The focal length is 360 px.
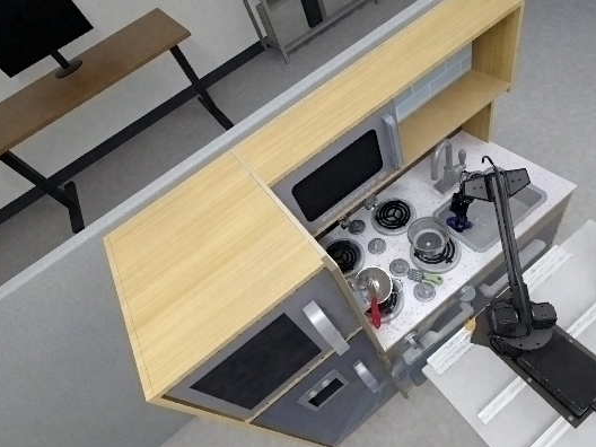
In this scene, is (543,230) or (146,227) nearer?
(146,227)

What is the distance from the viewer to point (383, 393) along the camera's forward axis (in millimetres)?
1141

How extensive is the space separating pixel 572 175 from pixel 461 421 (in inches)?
47.32

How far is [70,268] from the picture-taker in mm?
838

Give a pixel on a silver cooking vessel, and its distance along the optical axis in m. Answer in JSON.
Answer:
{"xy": [385, 285], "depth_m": 0.921}

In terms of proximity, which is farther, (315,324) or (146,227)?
(146,227)

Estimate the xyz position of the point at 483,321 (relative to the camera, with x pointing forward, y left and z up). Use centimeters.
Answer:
(74.9, -39.9, -20.9)

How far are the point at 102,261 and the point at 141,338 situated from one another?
0.384m

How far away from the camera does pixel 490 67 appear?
0.905m

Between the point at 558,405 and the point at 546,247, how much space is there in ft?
2.213

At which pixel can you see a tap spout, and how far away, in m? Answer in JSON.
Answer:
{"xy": [448, 145], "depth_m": 0.920}

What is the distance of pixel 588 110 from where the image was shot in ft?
5.715

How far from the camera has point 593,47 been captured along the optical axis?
1965mm

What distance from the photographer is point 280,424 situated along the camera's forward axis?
0.819 m

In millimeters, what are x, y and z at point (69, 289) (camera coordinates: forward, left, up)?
(869, 533, -154)

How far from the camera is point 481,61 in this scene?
91.8cm

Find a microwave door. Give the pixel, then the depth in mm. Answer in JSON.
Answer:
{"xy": [349, 159], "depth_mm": 755}

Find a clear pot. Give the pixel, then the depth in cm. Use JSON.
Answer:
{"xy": [424, 235], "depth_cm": 97.0}

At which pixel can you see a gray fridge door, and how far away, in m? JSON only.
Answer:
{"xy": [360, 392], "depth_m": 1.003}

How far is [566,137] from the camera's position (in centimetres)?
170.0

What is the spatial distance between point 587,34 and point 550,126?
829 mm

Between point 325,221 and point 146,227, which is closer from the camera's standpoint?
point 146,227
